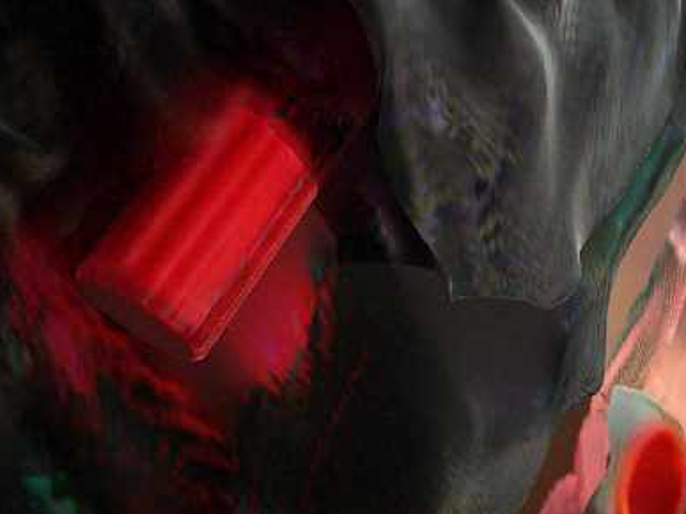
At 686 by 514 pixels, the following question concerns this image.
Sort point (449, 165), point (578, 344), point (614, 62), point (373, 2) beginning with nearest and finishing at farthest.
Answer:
point (373, 2) → point (449, 165) → point (614, 62) → point (578, 344)

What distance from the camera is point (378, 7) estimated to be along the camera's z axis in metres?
0.231

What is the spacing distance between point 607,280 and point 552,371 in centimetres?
6.3

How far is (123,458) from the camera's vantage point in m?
0.391

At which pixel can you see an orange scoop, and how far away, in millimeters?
[639, 488], 741 millimeters

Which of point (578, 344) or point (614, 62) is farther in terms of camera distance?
point (578, 344)

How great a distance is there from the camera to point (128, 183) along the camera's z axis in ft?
0.963

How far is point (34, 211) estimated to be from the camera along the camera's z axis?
0.960 ft

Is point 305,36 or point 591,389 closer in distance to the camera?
point 305,36

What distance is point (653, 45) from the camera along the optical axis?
43.7 cm

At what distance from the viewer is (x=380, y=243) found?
37.5 centimetres

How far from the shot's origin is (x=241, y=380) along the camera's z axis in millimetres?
349

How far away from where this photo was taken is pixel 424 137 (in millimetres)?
269

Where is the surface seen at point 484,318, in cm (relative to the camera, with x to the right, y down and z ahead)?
(5.7, 2.5, 46.1)

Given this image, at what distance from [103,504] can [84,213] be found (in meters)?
0.176

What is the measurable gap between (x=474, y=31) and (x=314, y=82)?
44 mm

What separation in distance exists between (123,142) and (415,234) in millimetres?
134

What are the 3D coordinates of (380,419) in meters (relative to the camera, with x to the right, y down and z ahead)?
(0.013, 0.058, 0.411)

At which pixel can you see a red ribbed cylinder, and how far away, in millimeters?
[181,270], 274 millimeters
